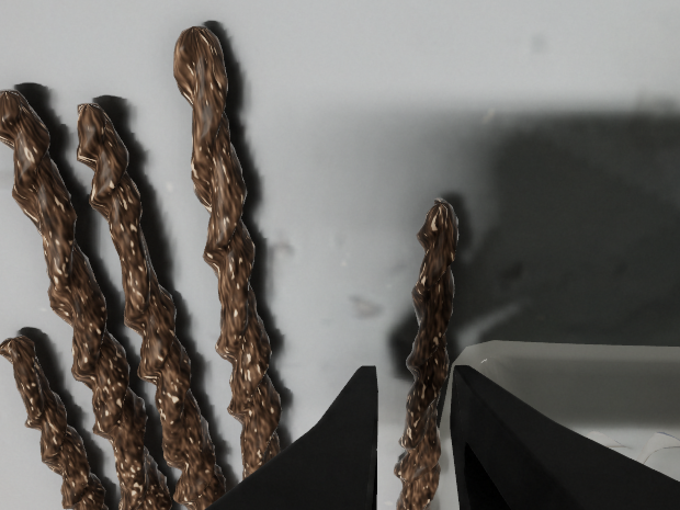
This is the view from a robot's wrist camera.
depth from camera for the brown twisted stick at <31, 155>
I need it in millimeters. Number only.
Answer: 85
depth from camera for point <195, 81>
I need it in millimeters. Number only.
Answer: 78
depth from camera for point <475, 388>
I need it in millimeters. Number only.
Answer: 88
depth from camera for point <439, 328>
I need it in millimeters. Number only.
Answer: 102
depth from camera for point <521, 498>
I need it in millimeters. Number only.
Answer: 65
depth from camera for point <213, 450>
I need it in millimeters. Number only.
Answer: 133
